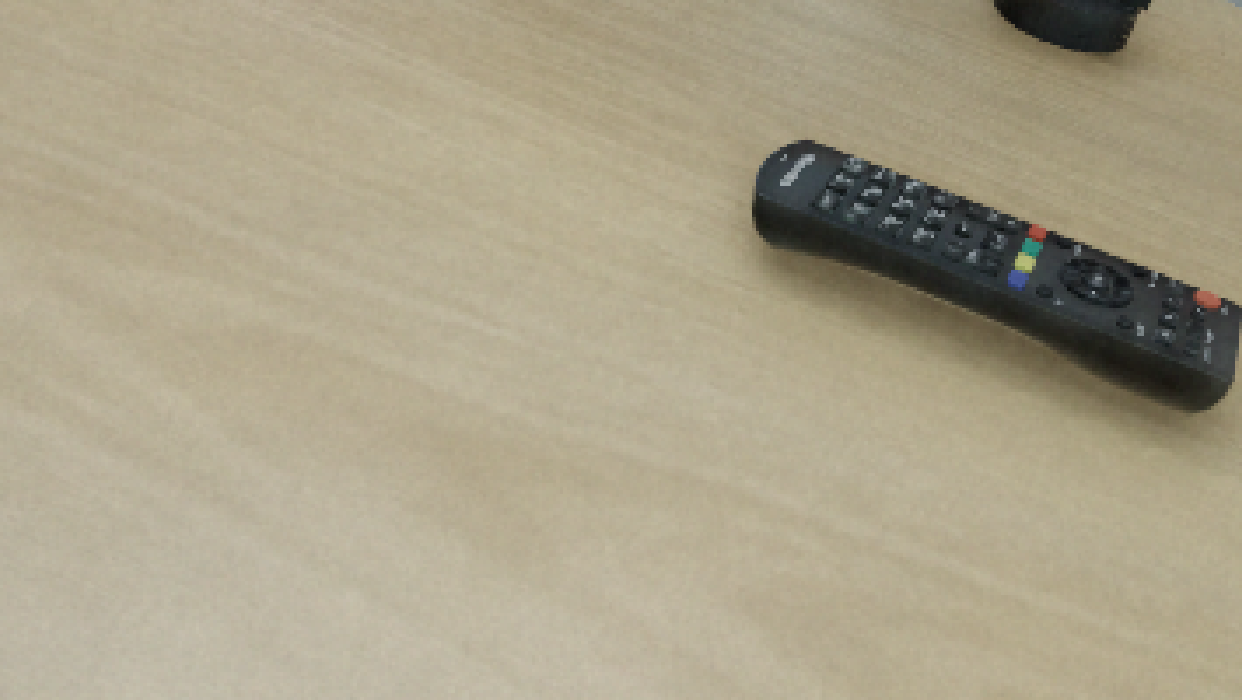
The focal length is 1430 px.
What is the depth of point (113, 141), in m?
0.43
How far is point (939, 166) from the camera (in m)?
0.55
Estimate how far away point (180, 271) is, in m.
0.39
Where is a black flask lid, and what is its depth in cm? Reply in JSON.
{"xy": [1086, 22], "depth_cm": 66.6}
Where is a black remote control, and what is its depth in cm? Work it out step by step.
Pixel: (1061, 285)
Endpoints: (755, 176), (1234, 368)
Size in pixels = √((1234 − 755)² + (368 − 176)²) = 516 px
Physical size ≈ 15.7 cm
Depth = focal length × physical size ÷ size in pixels = 1430 × 15.7 ÷ 516 = 43.5 cm
